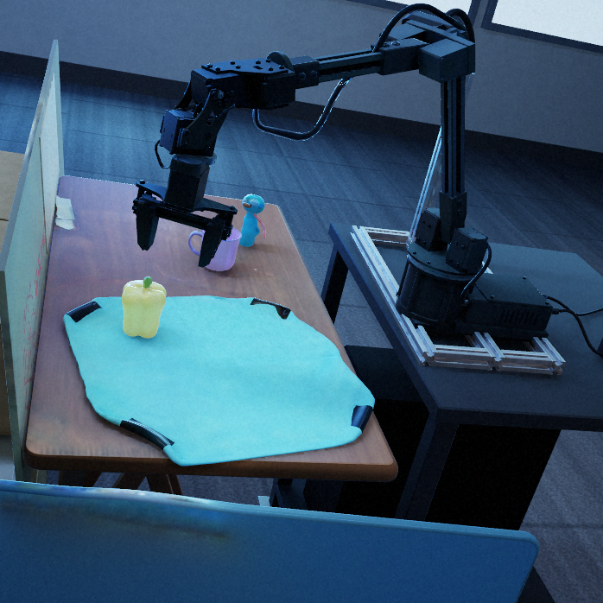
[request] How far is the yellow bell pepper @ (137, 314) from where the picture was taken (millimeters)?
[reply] 875 mm from the camera.
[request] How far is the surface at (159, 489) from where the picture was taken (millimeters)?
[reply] 1351 mm from the camera.
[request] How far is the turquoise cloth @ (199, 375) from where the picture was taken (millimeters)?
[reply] 853 mm from the camera.
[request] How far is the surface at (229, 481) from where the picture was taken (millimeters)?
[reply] 1806 mm from the camera.
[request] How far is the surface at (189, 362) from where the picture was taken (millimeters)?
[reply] 871 mm from the camera.
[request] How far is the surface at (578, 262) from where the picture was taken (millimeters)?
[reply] 1486 mm from the camera.
